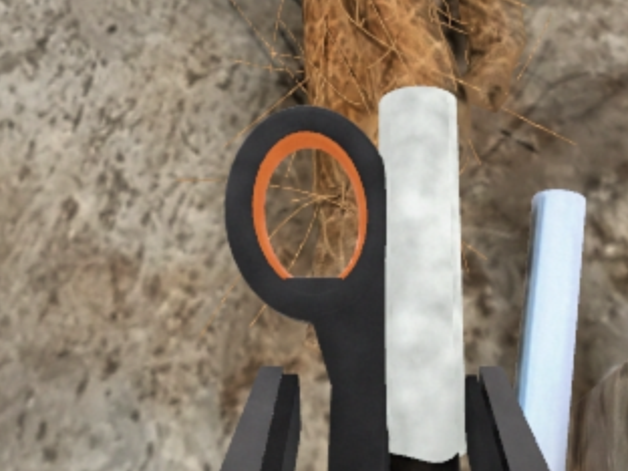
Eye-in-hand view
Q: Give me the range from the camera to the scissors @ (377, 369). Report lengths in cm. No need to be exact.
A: That's 12 cm.
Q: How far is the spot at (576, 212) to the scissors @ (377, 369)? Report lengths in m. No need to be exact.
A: Best guess: 0.14 m.
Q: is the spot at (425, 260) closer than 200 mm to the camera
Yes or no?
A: Yes
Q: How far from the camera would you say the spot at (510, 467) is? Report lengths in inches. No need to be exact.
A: It's about 4 in away.
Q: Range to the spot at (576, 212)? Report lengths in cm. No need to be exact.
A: It's 23 cm away.
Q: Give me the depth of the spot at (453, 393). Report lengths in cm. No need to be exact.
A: Roughly 11 cm.
